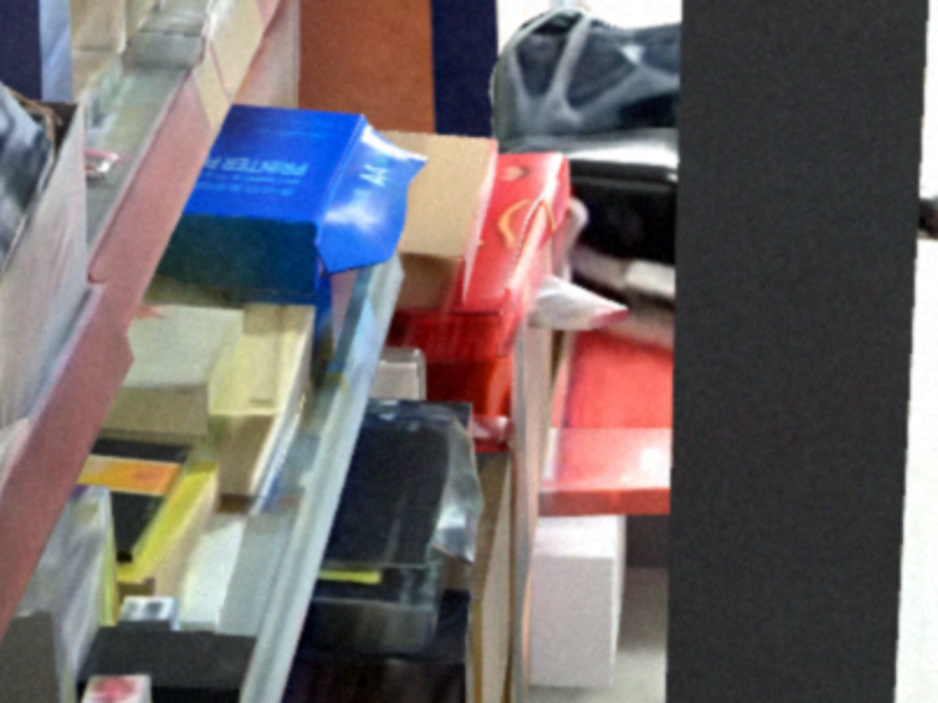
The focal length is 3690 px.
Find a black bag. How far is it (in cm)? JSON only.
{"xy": [541, 64], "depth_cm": 342.4}
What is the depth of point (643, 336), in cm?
323.3
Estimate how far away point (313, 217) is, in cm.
242.9
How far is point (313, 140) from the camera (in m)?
2.562
